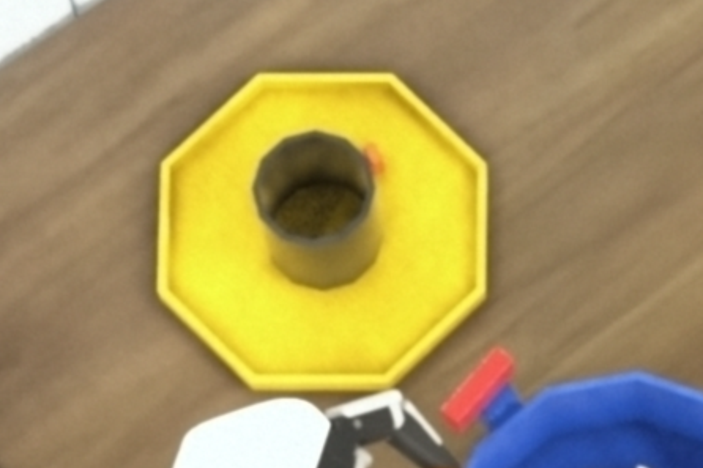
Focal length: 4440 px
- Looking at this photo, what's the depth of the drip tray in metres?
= 2.42
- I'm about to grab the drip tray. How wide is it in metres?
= 0.18
